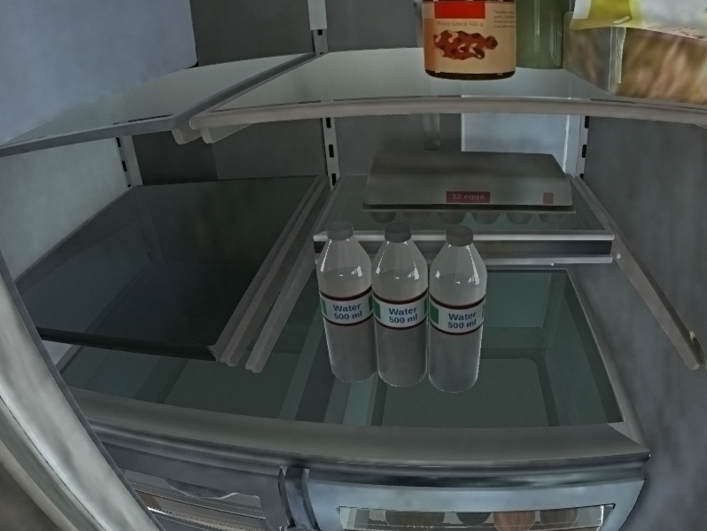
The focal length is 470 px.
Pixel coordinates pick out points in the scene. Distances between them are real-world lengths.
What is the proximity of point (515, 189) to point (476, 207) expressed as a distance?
0.05 meters

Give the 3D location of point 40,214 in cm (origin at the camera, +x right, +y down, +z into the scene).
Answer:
(-47.9, -7.4, 60.3)

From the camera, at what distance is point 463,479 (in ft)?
1.51

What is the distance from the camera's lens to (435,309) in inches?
19.49

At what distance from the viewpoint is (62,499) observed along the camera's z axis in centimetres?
16.6

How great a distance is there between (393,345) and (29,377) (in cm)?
42.3

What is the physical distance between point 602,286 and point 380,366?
13.56 inches

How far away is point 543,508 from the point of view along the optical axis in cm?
44.2

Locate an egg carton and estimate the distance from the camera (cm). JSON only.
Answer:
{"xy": [437, 181], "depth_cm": 51.5}

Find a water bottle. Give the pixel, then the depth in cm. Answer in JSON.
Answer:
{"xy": [466, 266], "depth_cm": 46.1}

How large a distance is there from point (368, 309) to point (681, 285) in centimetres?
34.0

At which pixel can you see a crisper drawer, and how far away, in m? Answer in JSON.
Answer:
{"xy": [536, 513], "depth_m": 0.474}

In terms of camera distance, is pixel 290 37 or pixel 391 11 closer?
pixel 391 11

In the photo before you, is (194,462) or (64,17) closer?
(64,17)

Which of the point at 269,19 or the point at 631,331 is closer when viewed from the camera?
the point at 631,331

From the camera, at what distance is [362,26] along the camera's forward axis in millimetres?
615

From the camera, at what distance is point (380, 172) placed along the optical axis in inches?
21.02

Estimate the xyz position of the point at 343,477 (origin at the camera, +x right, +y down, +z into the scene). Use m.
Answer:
(-0.012, 0.233, 0.479)

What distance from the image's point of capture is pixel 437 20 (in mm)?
300

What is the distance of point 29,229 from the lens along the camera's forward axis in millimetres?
583

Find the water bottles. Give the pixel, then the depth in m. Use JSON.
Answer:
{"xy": [397, 309], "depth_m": 0.498}
